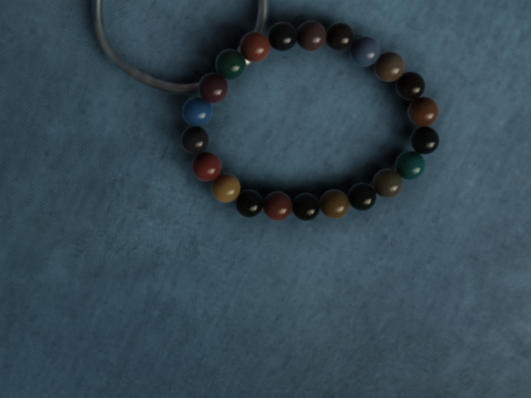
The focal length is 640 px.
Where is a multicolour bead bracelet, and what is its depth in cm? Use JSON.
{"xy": [331, 201], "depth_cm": 18.1}
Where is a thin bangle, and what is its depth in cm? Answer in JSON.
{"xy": [116, 59], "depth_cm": 18.1}
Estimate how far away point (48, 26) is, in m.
0.18
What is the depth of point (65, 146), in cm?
18.8
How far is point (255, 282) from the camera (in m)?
0.19
